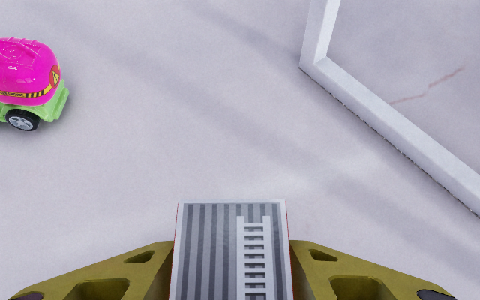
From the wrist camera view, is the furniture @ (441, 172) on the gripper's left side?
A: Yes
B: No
B
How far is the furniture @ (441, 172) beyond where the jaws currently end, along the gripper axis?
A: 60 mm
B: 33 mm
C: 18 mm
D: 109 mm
A
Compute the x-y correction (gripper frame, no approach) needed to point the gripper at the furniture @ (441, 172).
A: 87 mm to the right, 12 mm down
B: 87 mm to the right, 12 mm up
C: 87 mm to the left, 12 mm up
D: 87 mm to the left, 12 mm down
A
